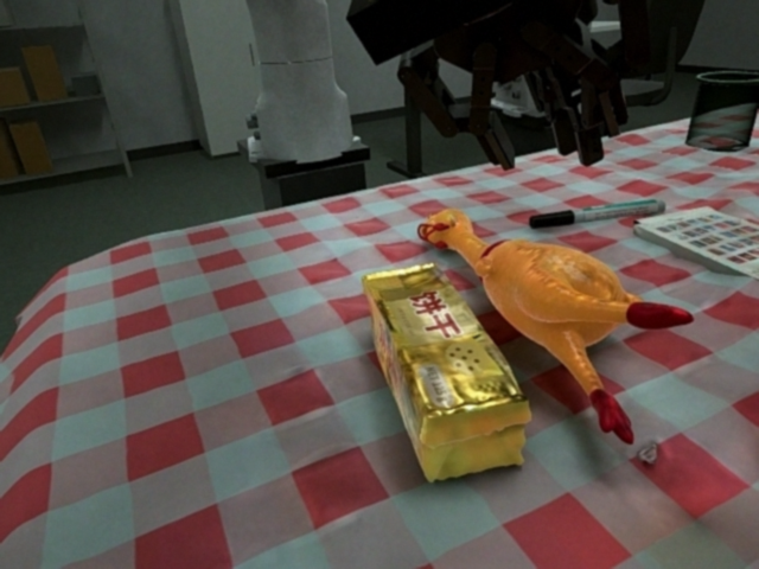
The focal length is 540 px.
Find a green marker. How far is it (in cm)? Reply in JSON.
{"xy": [582, 216], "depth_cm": 56.4}
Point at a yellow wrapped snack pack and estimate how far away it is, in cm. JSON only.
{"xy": [408, 312], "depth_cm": 34.8}
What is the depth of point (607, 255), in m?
0.504
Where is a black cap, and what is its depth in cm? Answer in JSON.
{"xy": [568, 219], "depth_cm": 56.3}
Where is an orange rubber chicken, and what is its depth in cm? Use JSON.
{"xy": [561, 301], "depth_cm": 31.0}
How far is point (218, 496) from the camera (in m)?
0.284
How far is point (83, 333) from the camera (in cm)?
44.2
